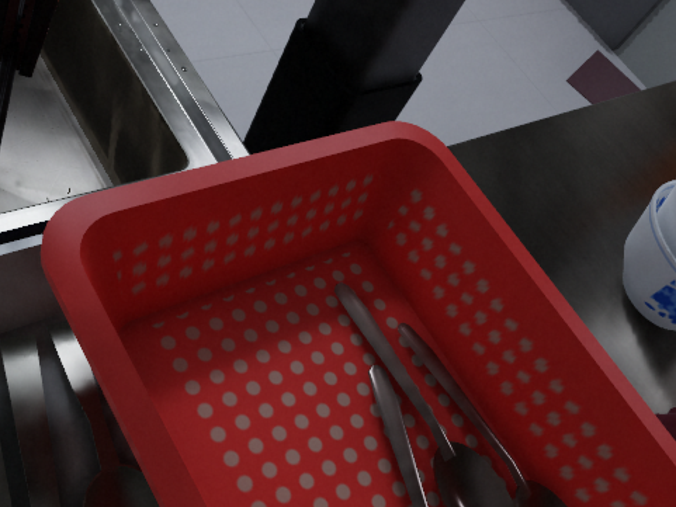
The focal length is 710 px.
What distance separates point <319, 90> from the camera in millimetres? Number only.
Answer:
1040
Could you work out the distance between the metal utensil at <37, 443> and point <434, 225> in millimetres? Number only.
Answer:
228
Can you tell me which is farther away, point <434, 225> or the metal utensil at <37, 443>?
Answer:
point <434, 225>
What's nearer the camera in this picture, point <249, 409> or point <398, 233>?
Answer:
point <249, 409>
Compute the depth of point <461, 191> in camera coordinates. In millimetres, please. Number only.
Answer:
385
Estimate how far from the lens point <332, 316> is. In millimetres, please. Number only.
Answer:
385
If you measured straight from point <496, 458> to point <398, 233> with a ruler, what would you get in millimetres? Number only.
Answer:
133
